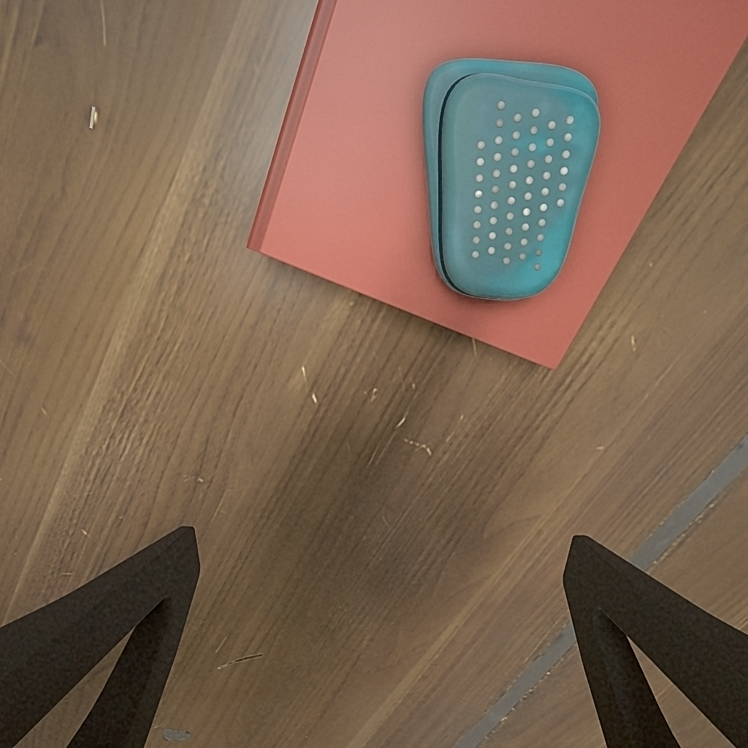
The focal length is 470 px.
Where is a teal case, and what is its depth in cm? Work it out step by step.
Pixel: (536, 158)
Endpoints: (426, 179), (588, 179)
Size in pixels = 588 − 426 = 162 px
Actual size ≈ 6.1 cm
Depth = focal length × actual size ÷ size in pixels = 470 × 6.1 ÷ 162 = 17.7 cm
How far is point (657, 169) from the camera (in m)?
0.197
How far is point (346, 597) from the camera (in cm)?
33.1
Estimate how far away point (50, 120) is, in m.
0.228
